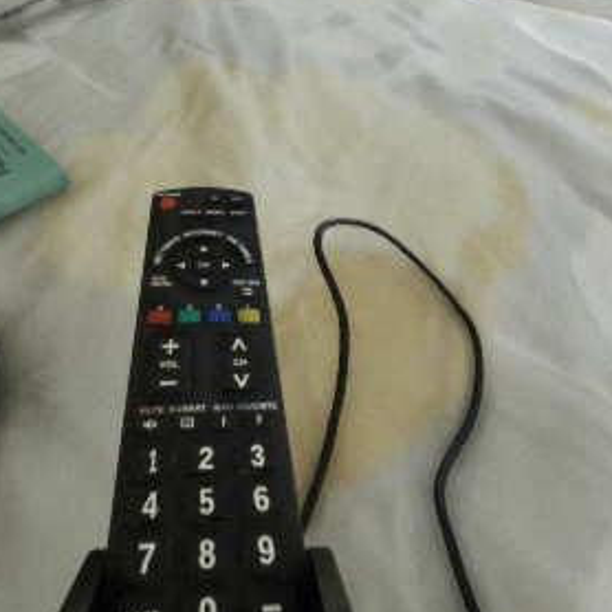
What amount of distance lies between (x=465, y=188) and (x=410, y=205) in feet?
0.189

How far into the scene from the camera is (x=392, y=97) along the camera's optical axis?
452mm

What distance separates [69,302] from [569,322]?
346 mm

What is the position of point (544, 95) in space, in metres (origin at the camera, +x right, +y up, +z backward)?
(0.262, 0.249, -0.474)

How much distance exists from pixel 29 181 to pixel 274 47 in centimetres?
37.5

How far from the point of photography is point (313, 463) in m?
0.229

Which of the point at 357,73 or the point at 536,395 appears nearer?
the point at 536,395

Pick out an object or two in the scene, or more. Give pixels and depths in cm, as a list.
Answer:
- black cord [311,500]: 20.6 cm

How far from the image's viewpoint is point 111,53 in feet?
1.375

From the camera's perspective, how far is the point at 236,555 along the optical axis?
103mm

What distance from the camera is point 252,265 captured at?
15.4cm

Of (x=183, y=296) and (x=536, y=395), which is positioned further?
(x=536, y=395)

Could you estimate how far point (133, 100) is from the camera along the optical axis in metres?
0.376

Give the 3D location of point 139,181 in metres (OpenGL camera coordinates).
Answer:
(-0.150, 0.112, -0.305)

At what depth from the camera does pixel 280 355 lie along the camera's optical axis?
0.258 meters

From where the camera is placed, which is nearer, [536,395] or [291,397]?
[291,397]

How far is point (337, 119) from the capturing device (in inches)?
16.41

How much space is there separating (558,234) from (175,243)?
340mm
